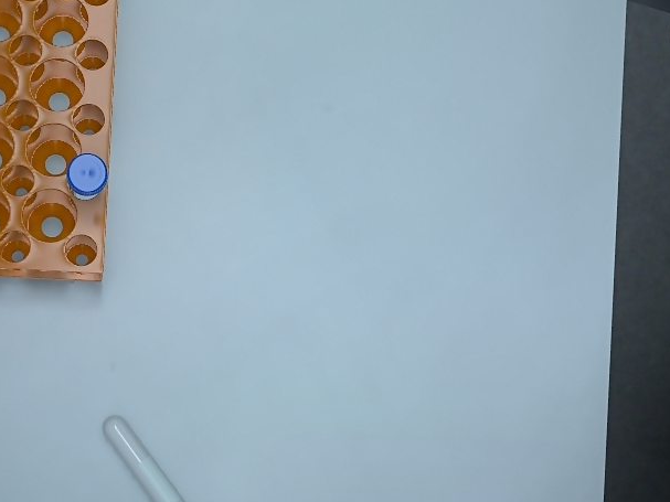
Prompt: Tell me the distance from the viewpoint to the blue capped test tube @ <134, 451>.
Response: About 104.3 centimeters.

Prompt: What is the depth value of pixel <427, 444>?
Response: About 108.1 centimeters.

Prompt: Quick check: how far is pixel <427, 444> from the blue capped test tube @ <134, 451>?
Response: About 17.3 centimeters.

